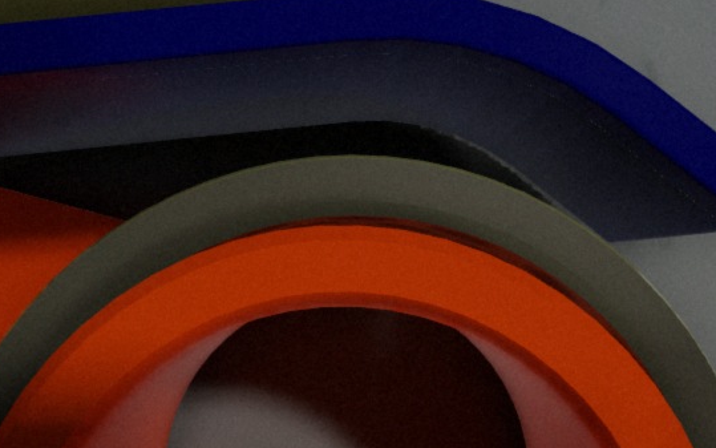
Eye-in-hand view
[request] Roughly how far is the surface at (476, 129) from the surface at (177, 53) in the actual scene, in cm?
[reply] 5.6 cm
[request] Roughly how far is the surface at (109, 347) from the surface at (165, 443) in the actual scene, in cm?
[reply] 5.9 cm
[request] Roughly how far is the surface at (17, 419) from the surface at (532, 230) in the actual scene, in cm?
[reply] 5.5 cm
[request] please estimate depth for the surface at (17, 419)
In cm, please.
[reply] 7.7 cm
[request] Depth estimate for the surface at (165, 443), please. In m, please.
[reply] 0.131 m
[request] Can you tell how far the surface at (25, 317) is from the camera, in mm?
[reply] 84 mm
